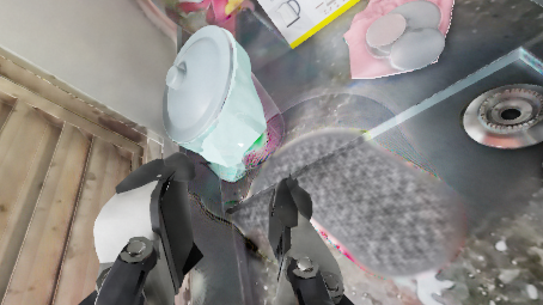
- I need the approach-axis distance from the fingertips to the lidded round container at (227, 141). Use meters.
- Roughly 0.24 m ahead of the tips.
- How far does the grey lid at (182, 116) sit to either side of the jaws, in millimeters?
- Estimate: 92 mm left.
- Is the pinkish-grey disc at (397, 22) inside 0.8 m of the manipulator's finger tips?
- Yes
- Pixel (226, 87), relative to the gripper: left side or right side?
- Should be left.
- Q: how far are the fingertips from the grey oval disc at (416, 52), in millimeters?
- Estimated at 400 mm.
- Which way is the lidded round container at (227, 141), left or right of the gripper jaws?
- Left, judging by the image.
